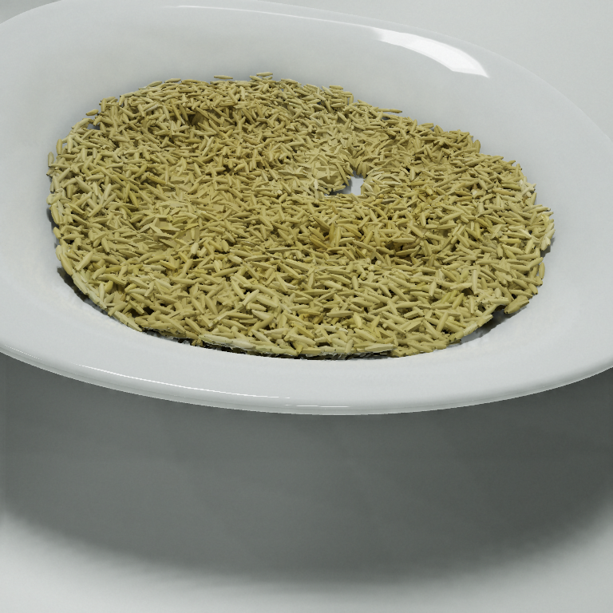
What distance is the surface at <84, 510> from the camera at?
Around 5.5 inches.
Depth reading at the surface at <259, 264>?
That's 6.8 inches.
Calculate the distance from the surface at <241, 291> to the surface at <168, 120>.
4.1 inches
